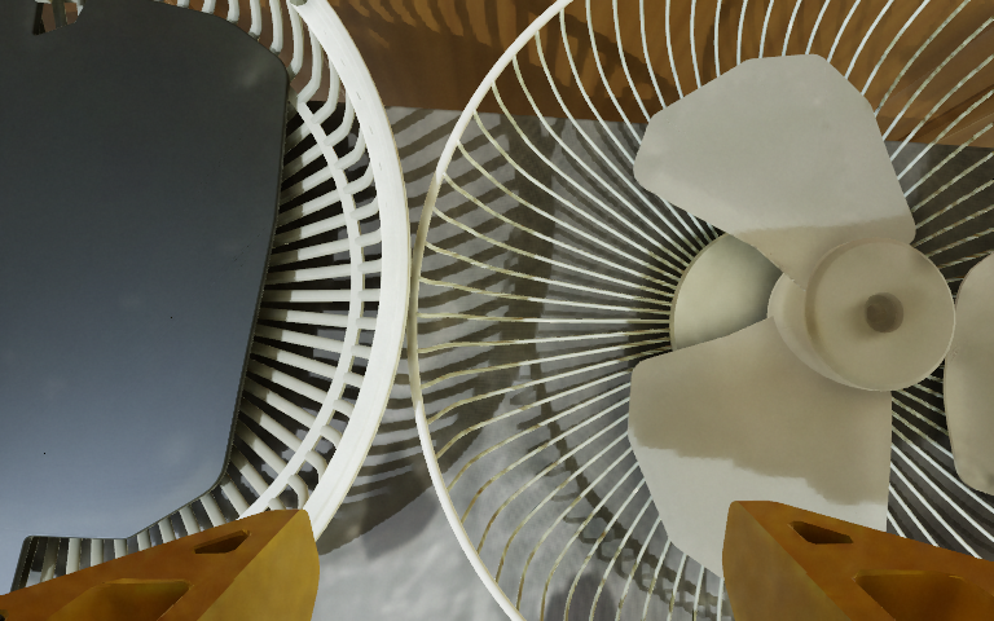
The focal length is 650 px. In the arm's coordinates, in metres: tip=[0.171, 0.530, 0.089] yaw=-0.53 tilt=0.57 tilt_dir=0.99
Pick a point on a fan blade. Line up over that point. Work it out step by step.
Fan blade: pixel (852, 344)
Where the gripper would land: (504, 441)
Error right in the image: about 0.103 m
Error up in the image: about 0.028 m
Image right, in the arm's axes = (cos(yaw), sin(yaw)) = (cos(-0.53), sin(-0.53)) = (0.863, -0.506)
Image up, in the arm's axes = (-sin(yaw), cos(yaw)) = (0.506, 0.863)
Move = error right * image right + error up * image up = 0.103 * (0.863, -0.506) + 0.028 * (0.506, 0.863) = (0.103, -0.028) m
New position = tip + move = (0.171, 0.530) + (0.103, -0.028) = (0.274, 0.502) m
Distance to move = sqrt(0.103^2 + (-0.028)^2) = 0.107 m
Lined up before the move (within 0.02 m)? 0.107 >= 0.02, so no
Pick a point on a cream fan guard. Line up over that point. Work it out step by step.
Cream fan guard: pixel (397, 256)
Where the gripper would land: (504, 441)
Error right in the image: about -0.026 m
Error up in the image: about 0.053 m
Image right, in the arm's axes = (cos(yaw), sin(yaw)) = (cos(-0.53), sin(-0.53)) = (0.863, -0.506)
Image up, in the arm's axes = (-sin(yaw), cos(yaw)) = (0.506, 0.863)
Move = error right * image right + error up * image up = -0.026 * (0.863, -0.506) + 0.053 * (0.506, 0.863) = (0.004, 0.059) m
New position = tip + move = (0.171, 0.530) + (0.004, 0.059) = (0.175, 0.589) m
Distance to move = sqrt(0.004^2 + 0.059^2) = 0.059 m
Lined up before the move (within 0.02 m)? 0.059 >= 0.02, so no
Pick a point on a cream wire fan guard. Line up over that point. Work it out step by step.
Cream wire fan guard: pixel (737, 285)
Where the gripper would land: (504, 441)
Error right in the image: about 0.082 m
Error up in the image: about 0.050 m
Image right, in the arm's axes = (cos(yaw), sin(yaw)) = (cos(-0.53), sin(-0.53)) = (0.863, -0.506)
Image up, in the arm's axes = (-sin(yaw), cos(yaw)) = (0.506, 0.863)
Move = error right * image right + error up * image up = 0.082 * (0.863, -0.506) + 0.050 * (0.506, 0.863) = (0.096, 0.002) m
New position = tip + move = (0.171, 0.530) + (0.096, 0.002) = (0.267, 0.532) m
Distance to move = sqrt(0.096^2 + 0.002^2) = 0.096 m
Lined up before the move (within 0.02 m)? 0.096 >= 0.02, so no
